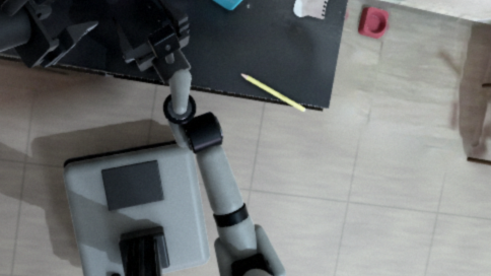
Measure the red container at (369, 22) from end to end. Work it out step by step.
Real size ~ 12.0 cm
Endpoints: (369, 36), (376, 8)
Size in pixels = sqrt((376 - 369)**2 + (36 - 8)**2) = 29 px
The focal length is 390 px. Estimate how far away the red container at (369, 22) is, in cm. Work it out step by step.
Depth = focal length * real size / size in pixels = 390 * 12.0 / 29 = 161.4 cm
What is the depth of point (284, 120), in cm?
167.1
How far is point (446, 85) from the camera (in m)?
1.774
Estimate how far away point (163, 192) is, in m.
1.411
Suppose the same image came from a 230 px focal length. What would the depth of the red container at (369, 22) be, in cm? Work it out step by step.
Depth = focal length * real size / size in pixels = 230 * 12.0 / 29 = 95.2 cm
